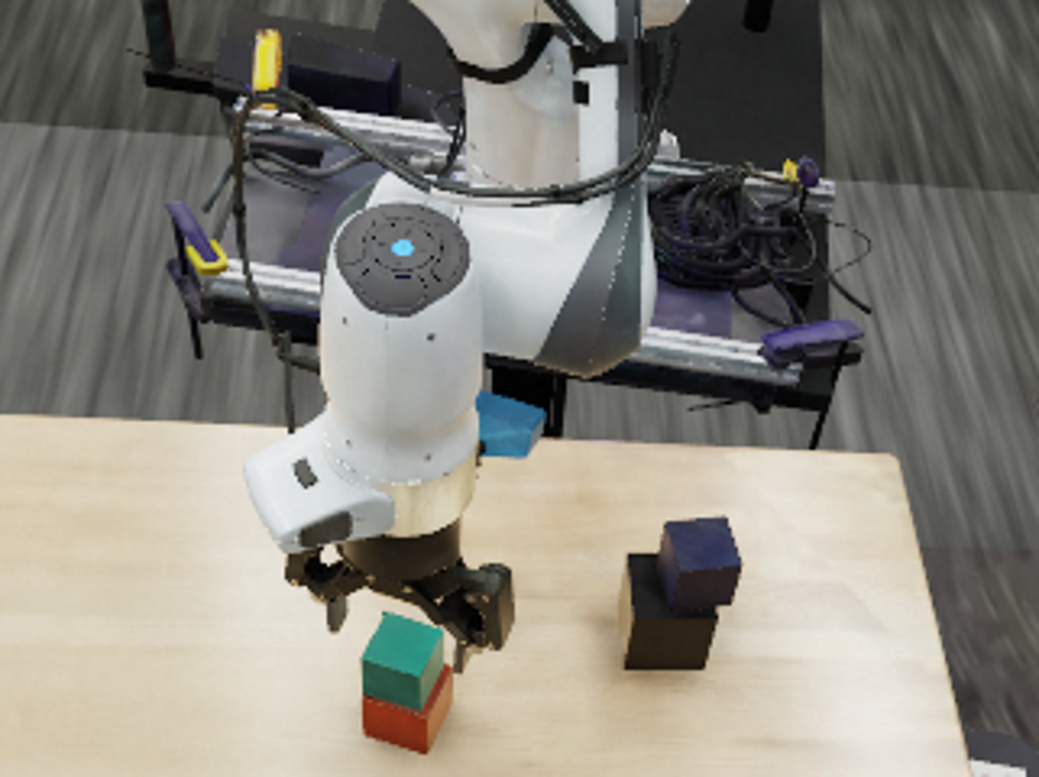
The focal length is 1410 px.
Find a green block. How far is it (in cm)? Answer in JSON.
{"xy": [390, 655], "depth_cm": 97.6}
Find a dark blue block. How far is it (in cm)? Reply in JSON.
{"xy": [684, 571], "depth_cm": 103.7}
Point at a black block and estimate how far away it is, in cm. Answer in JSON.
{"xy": [671, 645], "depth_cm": 109.7}
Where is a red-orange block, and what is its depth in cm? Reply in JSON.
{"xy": [399, 726], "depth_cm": 102.0}
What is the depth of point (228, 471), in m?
1.181
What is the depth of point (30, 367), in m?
2.562
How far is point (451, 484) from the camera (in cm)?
81.0
